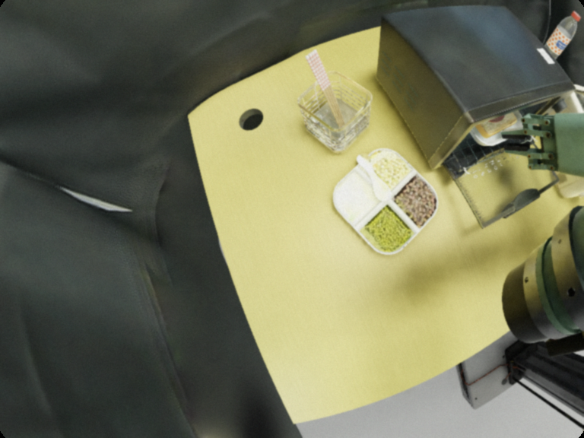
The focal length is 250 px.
What's the distance from my viewpoint to the white divided tray seen at (408, 176)?
Answer:
420 millimetres
Which one is less deep in the scene, the white scoop seen at (384, 195) or the point at (178, 263)?
Answer:
the white scoop seen at (384, 195)
the depth at the black toaster oven seen at (507, 69)?
Answer:
236 millimetres
